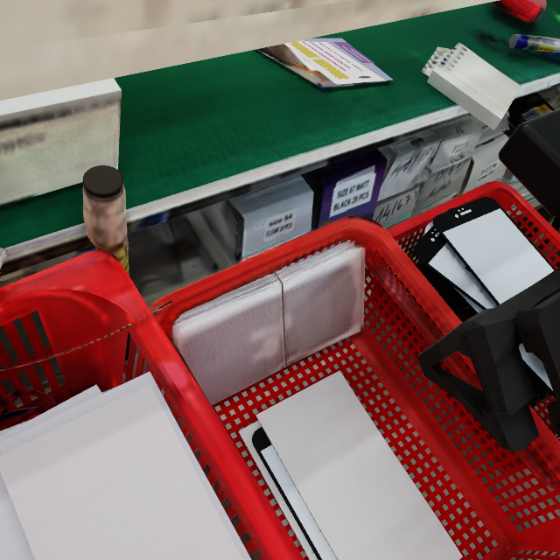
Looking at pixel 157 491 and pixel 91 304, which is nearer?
pixel 157 491

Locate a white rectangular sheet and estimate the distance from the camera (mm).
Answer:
[399,533], 404 mm

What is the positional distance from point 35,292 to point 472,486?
352 mm

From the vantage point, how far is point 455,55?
1.651ft

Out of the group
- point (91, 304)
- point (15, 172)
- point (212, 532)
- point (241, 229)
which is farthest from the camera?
point (241, 229)

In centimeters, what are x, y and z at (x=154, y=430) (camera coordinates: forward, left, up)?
(29.4, 6.5, -7.9)

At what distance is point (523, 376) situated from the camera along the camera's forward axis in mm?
261

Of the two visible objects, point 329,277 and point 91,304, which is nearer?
point 91,304

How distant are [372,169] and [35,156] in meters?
0.29

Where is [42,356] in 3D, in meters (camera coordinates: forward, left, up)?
(0.366, 0.153, -0.049)

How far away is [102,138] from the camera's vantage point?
13.36 inches

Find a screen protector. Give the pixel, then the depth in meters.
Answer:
(495, 237), 0.447 meters

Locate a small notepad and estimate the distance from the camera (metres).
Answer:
[496,90], 0.485 metres

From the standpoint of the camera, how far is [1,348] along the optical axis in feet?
1.10

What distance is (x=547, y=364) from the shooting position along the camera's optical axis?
243 mm

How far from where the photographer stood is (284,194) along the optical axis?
0.48 m

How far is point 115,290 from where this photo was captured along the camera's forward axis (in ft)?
1.08

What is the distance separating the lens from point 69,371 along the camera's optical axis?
15.73 inches

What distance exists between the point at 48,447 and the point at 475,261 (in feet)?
1.05

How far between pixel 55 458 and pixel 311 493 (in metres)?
0.20
